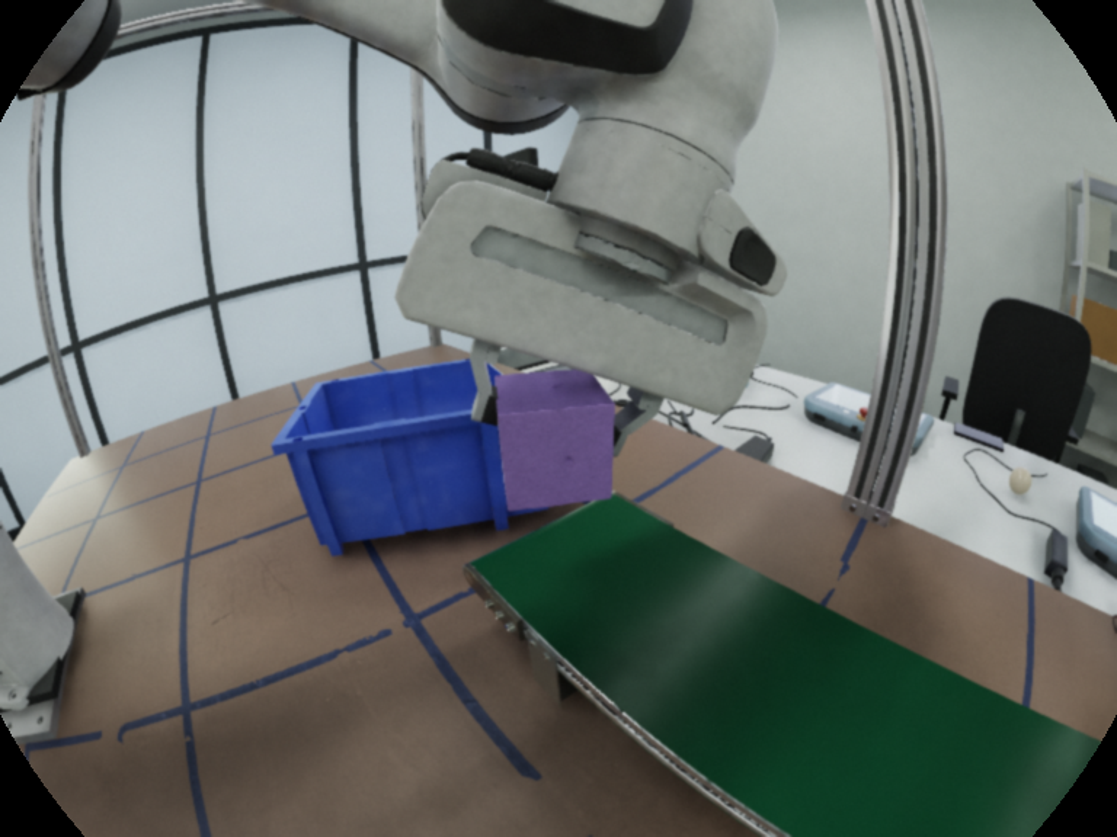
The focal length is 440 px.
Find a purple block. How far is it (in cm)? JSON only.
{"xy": [572, 432], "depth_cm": 22.3}
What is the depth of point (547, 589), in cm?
29.1
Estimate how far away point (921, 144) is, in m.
0.25
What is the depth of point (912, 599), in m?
0.30
